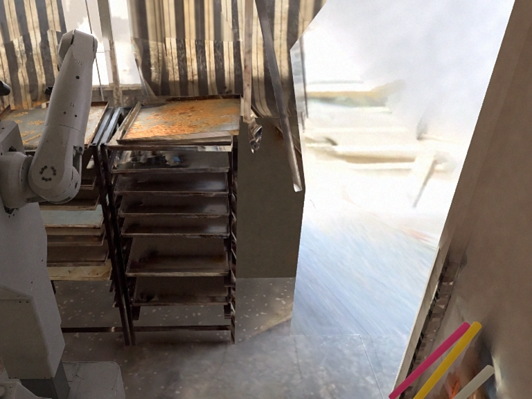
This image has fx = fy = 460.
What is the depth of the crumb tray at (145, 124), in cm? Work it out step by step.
True size: about 47.1 cm
Edge pixels: (125, 123), (240, 113)
Size in the image = sqrt((240 - 125)^2 + (123 - 113)^2) = 115 px
Depth = focal length * true size / size in the image = 460 * 47.1 / 115 = 188.4 cm
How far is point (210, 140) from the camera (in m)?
1.723
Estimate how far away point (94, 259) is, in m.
2.017
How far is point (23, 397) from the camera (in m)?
1.438
